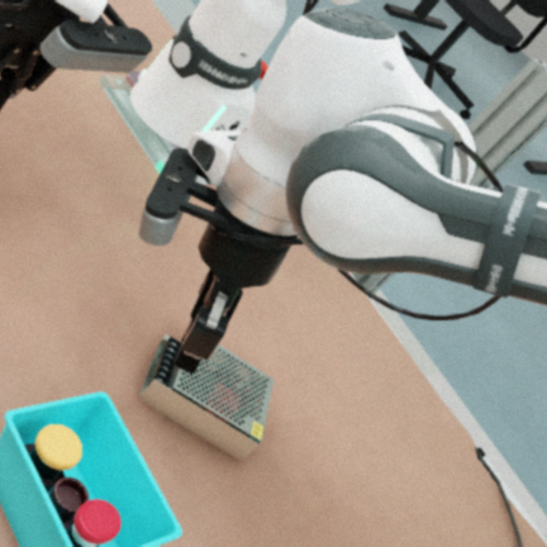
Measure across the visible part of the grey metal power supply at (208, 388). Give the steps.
True size: about 13.8 cm
Opposite edges: (154, 356), (264, 423)
Size in pixels = sqrt((264 - 154)^2 + (423 - 356)^2) = 129 px
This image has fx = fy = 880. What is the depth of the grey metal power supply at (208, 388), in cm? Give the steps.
Distance = focal length * true size / size in pixels = 880 * 13.8 / 129 = 94.1 cm
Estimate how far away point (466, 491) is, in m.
1.118
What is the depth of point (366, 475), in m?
1.032
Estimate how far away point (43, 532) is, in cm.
69.3
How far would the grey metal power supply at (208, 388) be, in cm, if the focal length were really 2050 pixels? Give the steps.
Distance = focal length * true size / size in pixels = 2050 * 13.8 / 129 = 219.3 cm
